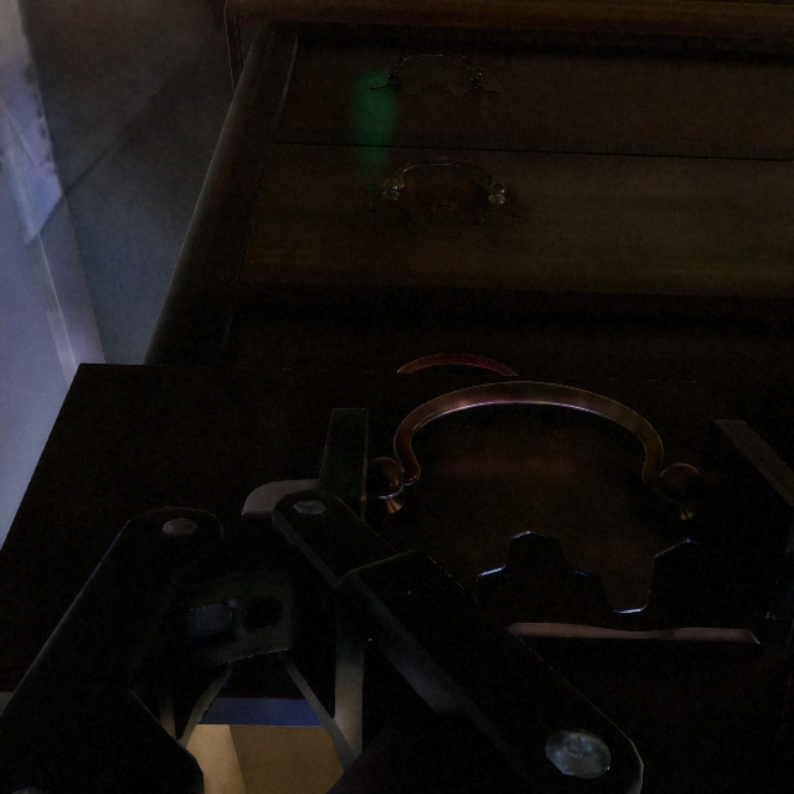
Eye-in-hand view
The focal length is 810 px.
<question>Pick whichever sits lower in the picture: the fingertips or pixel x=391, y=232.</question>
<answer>the fingertips</answer>
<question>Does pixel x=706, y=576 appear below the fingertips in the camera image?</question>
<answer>yes</answer>
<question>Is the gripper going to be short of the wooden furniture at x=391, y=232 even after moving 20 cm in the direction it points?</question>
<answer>yes</answer>
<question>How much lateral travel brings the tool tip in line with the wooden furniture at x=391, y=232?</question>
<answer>left: 3.0 cm</answer>
